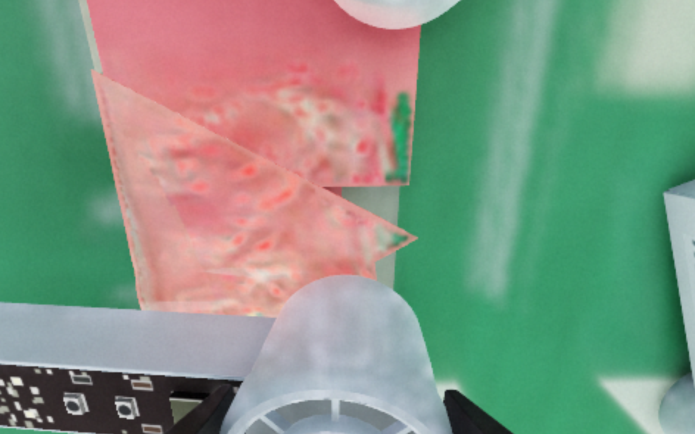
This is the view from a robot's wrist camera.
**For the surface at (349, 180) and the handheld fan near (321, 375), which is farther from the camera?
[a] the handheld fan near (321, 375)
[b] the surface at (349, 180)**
[b]

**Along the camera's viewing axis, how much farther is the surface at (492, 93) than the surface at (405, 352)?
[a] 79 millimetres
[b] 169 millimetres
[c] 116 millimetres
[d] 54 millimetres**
[d]

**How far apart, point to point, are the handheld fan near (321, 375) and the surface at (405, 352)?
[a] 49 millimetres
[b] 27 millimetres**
[b]

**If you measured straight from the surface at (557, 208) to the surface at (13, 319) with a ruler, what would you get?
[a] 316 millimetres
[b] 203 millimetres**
[b]

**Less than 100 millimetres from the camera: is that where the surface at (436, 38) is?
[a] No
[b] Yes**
[a]

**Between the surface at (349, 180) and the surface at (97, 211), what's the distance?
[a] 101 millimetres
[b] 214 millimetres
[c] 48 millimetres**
[a]

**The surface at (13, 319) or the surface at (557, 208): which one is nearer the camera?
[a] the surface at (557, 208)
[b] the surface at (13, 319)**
[b]

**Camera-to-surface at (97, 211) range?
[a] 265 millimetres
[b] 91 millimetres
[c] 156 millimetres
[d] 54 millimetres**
[c]

